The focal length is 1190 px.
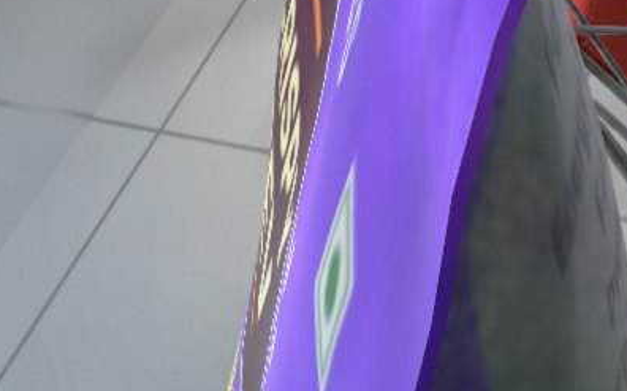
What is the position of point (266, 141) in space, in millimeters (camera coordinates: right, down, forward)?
(-68, -78, 1728)

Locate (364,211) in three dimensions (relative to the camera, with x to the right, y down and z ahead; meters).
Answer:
(0.003, 0.001, 0.070)

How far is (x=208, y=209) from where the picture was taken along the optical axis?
5.548ft

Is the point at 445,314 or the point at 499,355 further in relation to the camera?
the point at 499,355

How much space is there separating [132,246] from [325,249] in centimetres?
164.2

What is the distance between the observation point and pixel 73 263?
5.657 feet

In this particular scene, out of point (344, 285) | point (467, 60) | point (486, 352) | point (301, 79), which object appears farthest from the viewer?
point (301, 79)

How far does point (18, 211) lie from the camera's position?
183.1cm

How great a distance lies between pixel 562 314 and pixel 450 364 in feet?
0.132

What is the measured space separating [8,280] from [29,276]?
0.034 m

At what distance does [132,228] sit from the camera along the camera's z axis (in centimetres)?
172.3

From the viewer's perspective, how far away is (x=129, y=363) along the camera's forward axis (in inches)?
62.27

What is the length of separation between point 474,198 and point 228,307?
4.894ft

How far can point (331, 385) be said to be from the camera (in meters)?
0.073

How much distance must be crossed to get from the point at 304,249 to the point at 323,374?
0.021 metres

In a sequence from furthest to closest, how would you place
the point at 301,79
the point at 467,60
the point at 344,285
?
the point at 301,79 > the point at 344,285 > the point at 467,60

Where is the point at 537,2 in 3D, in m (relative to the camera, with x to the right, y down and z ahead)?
(0.024, -0.021, 0.128)

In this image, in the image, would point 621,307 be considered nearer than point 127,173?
Yes

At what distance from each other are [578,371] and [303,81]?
0.049m

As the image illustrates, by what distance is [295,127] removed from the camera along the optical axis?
151 millimetres

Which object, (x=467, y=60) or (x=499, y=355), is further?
(x=499, y=355)

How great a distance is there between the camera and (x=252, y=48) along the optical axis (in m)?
1.857

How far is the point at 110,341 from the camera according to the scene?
5.300 ft
